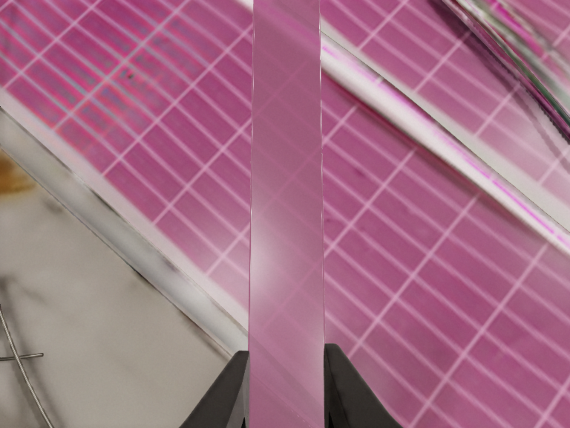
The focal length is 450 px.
Question: Looking at this photo, what's the depth of the spot at (519,384)?
Answer: 15.7 centimetres.

Question: What's the range from the camera to the spot at (375,91)?
Answer: 19.5 centimetres.

Question: distance camera the spot at (73,305)
Answer: 16.7 centimetres.

Question: Is the spot at (381,66) at a shallower depth than the clear ruler at (292,392)? Return a boolean.
Answer: False

Question: distance between the spot at (341,241) and the clear ruler at (292,392)?
Answer: 8.3 centimetres.

